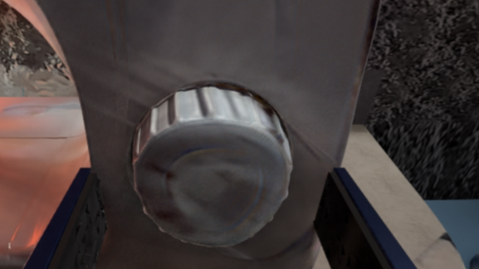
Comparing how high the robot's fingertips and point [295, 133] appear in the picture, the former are lower.
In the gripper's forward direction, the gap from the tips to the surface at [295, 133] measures 2.2 cm.
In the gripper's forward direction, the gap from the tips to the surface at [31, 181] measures 6.8 cm.
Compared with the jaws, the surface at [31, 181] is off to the left.
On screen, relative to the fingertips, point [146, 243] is lower.
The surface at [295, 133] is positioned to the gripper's right.
